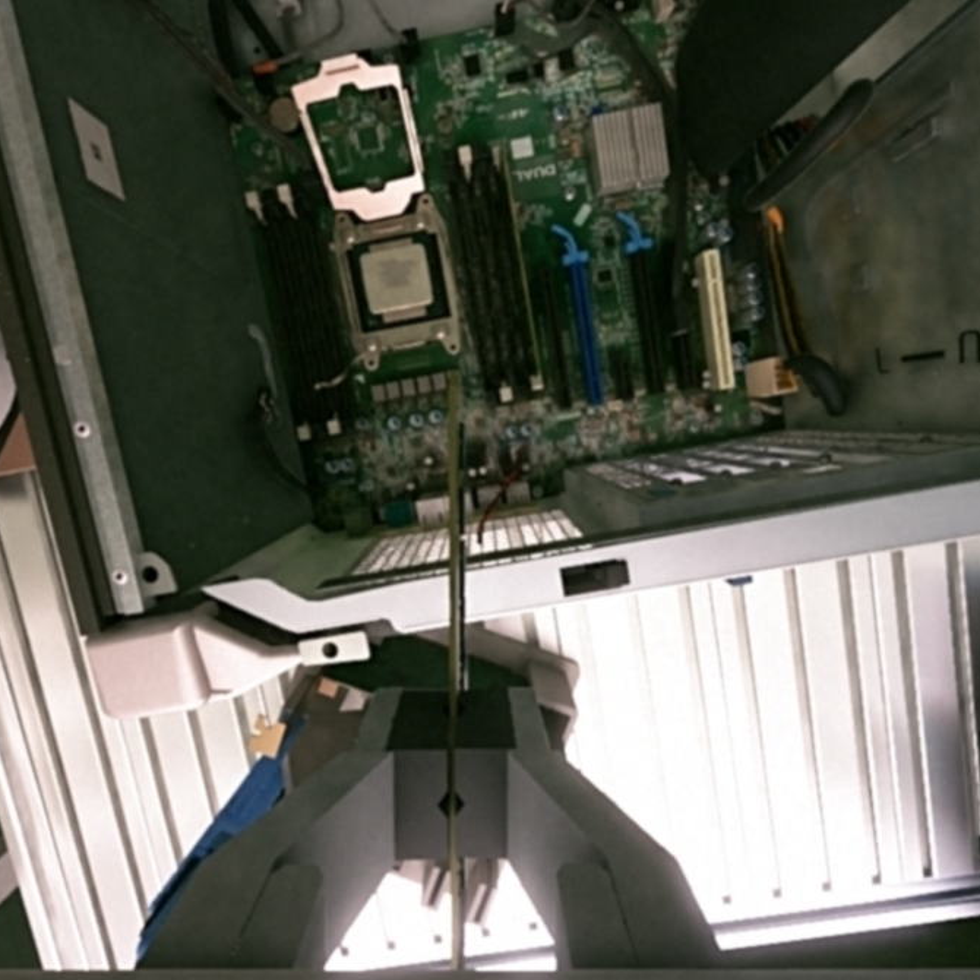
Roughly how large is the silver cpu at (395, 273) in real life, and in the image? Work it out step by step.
True span ~ 5.0 cm
Edges: (389, 240), (405, 318)
Span in pixels = sqrt((405 - 389)**2 + (318 - 240)**2) = 80 px
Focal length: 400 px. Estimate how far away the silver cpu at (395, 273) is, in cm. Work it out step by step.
Distance = focal length * true span / span in pixels = 400 * 5.0 / 80 = 25.0 cm
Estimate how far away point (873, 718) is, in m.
0.309
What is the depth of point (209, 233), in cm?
22.5
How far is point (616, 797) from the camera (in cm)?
32.0
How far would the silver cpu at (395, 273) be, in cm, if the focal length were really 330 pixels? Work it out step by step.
Distance = focal length * true span / span in pixels = 330 * 5.0 / 80 = 20.6 cm
